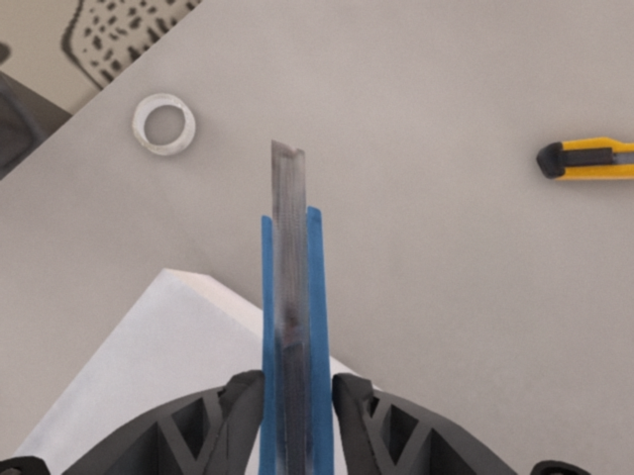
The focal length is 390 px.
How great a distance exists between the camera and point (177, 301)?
18.1cm

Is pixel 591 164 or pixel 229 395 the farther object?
pixel 591 164

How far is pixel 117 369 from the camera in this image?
0.582 ft

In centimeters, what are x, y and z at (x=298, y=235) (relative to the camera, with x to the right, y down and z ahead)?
(-0.5, -0.1, 11.2)

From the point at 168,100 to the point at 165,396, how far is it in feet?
0.728

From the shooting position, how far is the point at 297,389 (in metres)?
0.102

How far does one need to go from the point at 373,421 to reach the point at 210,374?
0.124 m

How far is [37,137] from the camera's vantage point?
0.410m

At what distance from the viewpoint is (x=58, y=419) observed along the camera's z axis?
0.175 metres

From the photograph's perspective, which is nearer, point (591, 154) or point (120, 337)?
point (120, 337)

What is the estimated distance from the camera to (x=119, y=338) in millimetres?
179

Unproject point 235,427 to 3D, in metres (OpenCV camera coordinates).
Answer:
(-0.016, 0.038, 0.078)

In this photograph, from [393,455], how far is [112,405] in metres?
0.146

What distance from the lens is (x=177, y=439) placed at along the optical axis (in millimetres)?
65

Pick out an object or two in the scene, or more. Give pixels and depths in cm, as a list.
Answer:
- clear tape roll (180,142): 29.6 cm
- blue box cutter (285,275): 11.1 cm
- yellow box cutter (594,157): 28.5 cm

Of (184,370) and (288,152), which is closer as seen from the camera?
(288,152)

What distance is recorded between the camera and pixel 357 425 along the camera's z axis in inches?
2.99

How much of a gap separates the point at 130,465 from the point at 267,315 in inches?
1.93
